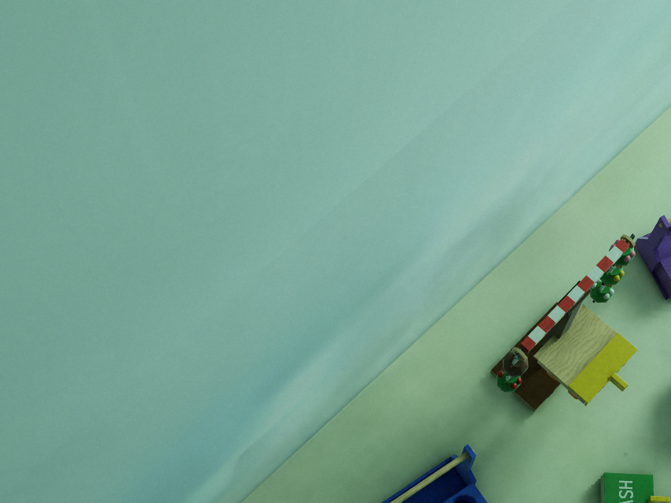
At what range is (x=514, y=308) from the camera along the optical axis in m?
2.40

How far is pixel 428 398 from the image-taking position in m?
2.34

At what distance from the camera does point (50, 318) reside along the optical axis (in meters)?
1.15

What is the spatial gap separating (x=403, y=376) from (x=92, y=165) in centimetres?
141.4

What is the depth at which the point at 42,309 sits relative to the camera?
3.673 feet

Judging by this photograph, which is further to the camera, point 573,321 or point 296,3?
point 573,321

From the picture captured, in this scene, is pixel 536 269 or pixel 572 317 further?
pixel 536 269

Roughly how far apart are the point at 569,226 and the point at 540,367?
0.27 m

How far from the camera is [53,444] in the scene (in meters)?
1.38

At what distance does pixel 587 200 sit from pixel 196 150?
146.6cm

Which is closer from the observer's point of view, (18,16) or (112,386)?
(18,16)

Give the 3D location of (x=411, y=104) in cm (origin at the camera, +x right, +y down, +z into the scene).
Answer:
(7.8, -15.2, 143.0)

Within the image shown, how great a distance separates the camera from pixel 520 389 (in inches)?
91.60

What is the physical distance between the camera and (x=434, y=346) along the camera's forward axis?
2374 millimetres

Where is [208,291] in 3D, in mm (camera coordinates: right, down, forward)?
(-128, 40, 1388)

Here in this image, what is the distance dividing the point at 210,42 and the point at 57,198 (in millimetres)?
158

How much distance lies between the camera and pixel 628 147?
8.221 ft
